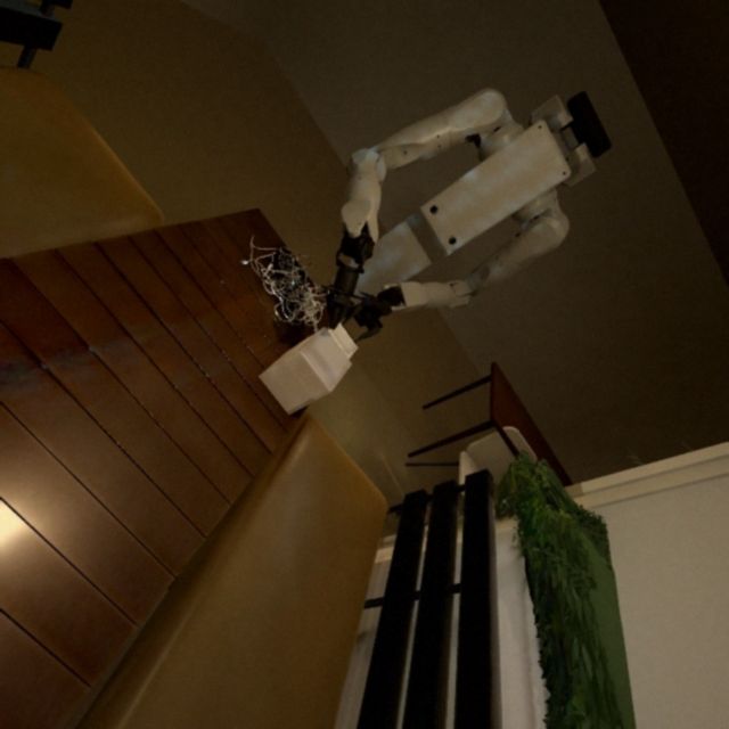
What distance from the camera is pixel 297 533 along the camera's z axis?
4.377ft

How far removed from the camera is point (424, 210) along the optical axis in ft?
4.38

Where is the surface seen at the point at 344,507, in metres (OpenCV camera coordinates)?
(-0.079, 0.564, 1.571)

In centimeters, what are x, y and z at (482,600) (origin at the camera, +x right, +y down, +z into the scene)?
(34.4, 69.0, 116.4)

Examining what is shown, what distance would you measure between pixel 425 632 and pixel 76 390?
113.8 cm

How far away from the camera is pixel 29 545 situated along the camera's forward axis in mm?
542

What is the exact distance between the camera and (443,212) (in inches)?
51.97

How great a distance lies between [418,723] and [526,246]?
1.43 meters

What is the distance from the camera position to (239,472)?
86.1 cm

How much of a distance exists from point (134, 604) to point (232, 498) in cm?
24.4

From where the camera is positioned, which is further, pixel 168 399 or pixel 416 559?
pixel 416 559

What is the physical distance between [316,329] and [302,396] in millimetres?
339

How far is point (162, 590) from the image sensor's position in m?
0.65

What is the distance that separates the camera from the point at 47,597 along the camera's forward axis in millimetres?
534

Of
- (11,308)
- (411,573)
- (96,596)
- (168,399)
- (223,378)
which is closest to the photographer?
(96,596)

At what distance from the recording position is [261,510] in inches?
49.63

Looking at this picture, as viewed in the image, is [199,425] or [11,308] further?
[199,425]

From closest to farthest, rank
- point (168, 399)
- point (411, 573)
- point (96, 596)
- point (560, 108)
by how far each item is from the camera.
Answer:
point (96, 596) → point (168, 399) → point (560, 108) → point (411, 573)

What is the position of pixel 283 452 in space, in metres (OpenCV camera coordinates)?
(-0.296, 0.321, 1.449)

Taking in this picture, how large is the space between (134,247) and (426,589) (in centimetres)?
130.8

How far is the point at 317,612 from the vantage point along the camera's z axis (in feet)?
4.13

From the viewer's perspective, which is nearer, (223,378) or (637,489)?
(223,378)

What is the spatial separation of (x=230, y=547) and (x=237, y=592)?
118 millimetres
